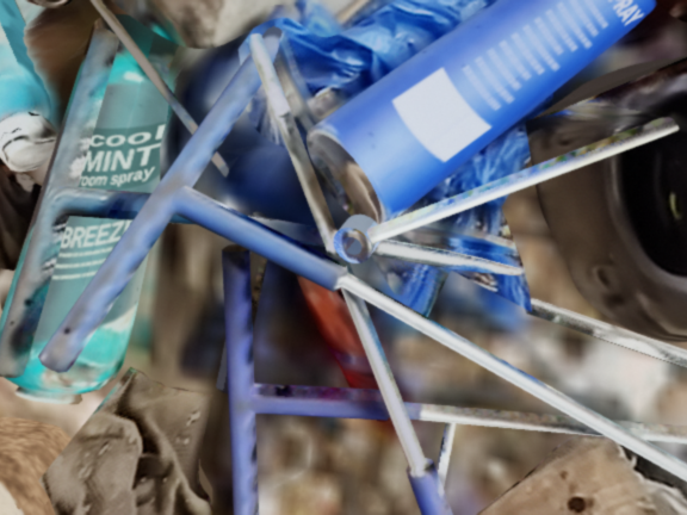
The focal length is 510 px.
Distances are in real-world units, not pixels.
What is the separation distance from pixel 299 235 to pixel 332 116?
62 millimetres

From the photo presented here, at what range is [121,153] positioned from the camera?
270 mm

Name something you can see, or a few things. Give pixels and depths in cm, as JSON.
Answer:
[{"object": "blue spray can", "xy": [474, 63], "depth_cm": 24.3}]

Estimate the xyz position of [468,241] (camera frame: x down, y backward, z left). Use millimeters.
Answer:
(-9, -277, -67)

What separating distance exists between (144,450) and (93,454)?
2.5 cm

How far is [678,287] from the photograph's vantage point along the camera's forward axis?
23.2cm

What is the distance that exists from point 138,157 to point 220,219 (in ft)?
0.253

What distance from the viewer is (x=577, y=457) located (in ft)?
0.847

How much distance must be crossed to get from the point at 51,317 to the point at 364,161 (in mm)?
169

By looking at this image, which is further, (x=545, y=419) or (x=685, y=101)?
(x=545, y=419)

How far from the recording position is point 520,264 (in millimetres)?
273

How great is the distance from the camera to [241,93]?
0.864 ft

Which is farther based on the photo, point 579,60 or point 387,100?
point 579,60

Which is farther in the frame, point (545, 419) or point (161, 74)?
point (161, 74)

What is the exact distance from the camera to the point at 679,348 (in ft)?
0.845

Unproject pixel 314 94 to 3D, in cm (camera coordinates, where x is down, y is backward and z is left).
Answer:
(-8.8, -27.5, 1.6)

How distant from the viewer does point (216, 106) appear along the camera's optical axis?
0.850ft

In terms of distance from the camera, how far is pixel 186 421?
275mm
